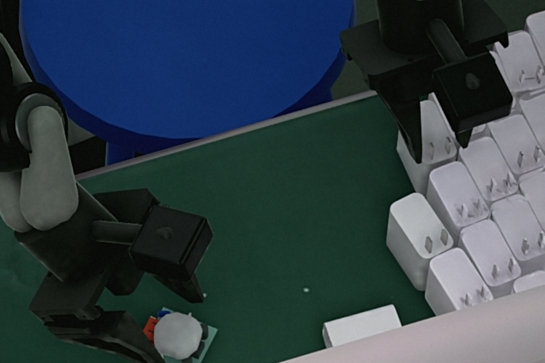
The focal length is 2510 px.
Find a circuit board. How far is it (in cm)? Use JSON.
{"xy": [183, 335], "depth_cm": 178.2}
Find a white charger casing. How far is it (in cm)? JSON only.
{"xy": [420, 242], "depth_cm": 177.0}
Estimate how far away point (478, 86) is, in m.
1.644
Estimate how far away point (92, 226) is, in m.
1.688
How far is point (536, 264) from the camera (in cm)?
177.2
